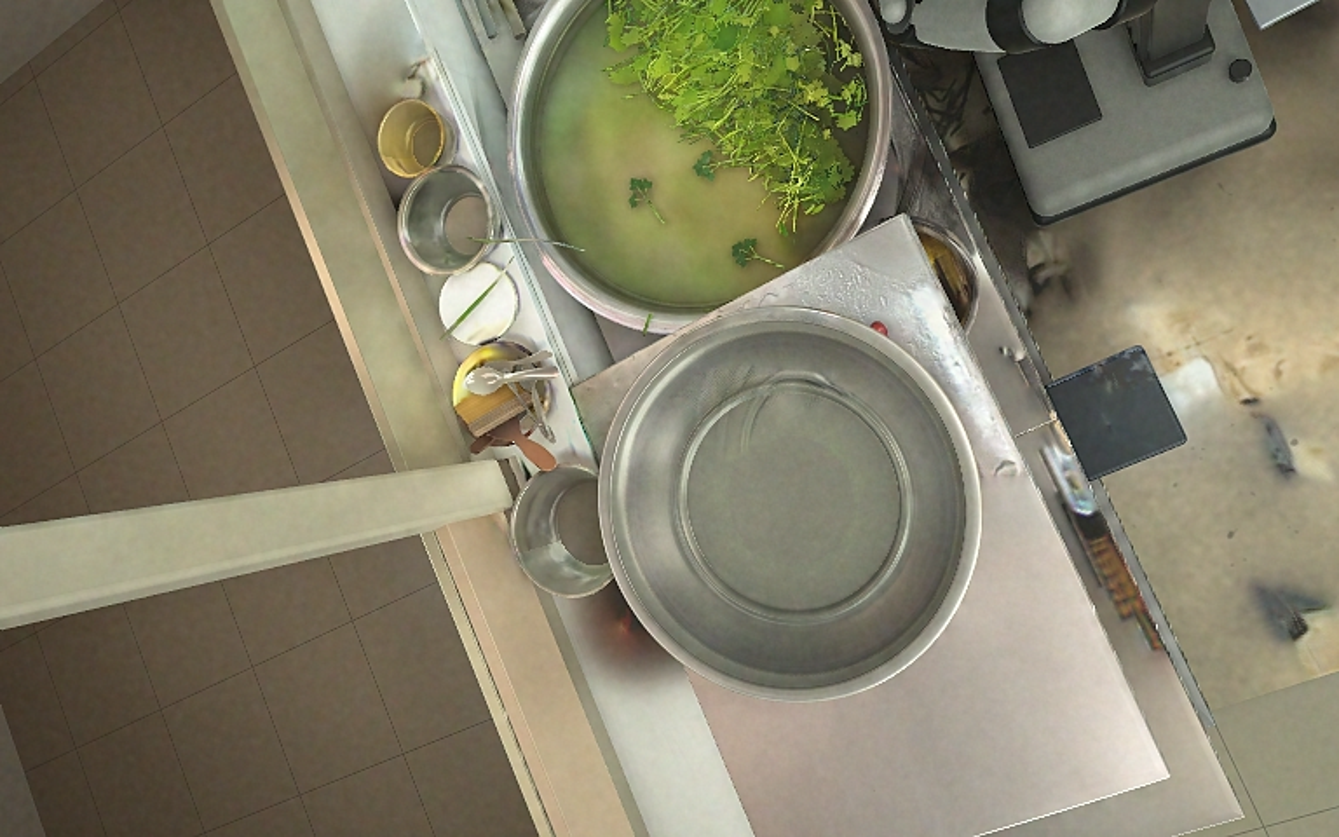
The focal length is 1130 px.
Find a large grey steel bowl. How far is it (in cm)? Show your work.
Pixel: (820, 551)
Opposite edges: (790, 305), (790, 702)
Span in the image = 702 − 305 = 397 px
Actual span ≈ 53.7 cm
Depth = focal length × actual span / span in the image = 1130 × 53.7 / 397 = 152.8 cm
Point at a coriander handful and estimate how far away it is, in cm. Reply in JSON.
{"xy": [808, 126], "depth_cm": 177.8}
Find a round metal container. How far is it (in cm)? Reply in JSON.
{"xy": [433, 217], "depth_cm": 193.4}
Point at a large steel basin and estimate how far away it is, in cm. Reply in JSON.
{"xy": [576, 143], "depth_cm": 193.3}
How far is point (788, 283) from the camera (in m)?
1.71
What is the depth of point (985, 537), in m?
1.62
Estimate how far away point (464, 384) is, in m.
1.89
